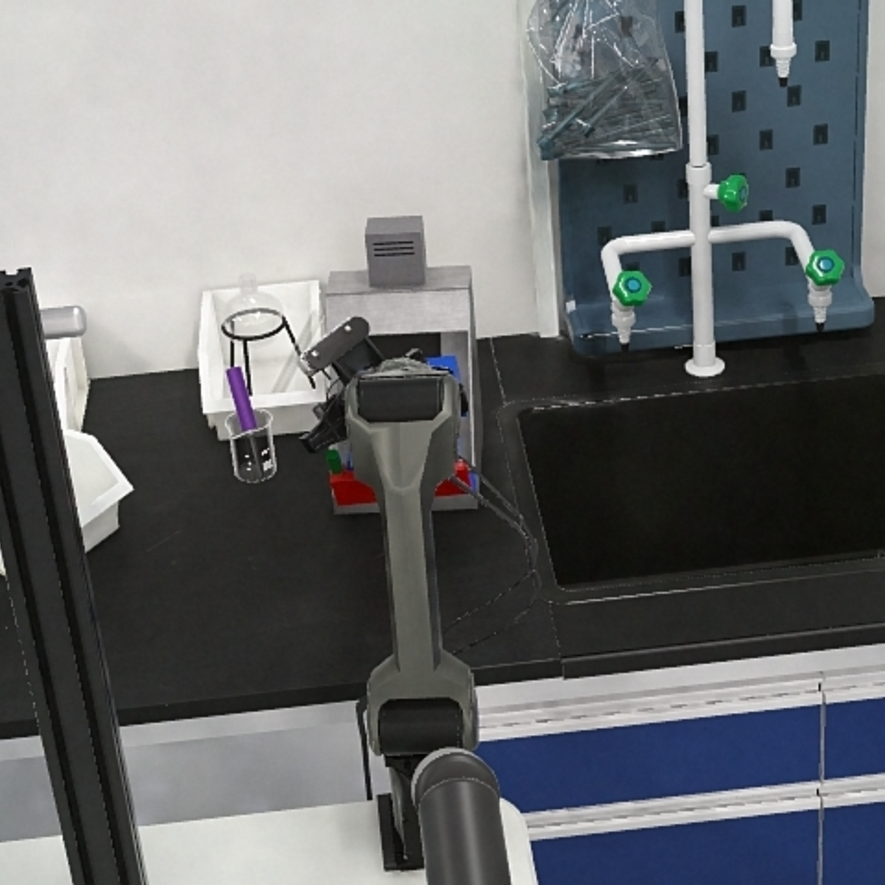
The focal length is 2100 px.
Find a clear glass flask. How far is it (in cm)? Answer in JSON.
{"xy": [242, 308], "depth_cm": 254.8}
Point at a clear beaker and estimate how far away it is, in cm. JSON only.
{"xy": [247, 445], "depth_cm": 246.9}
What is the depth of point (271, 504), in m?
2.45
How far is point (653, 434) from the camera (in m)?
2.62
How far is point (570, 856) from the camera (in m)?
2.30
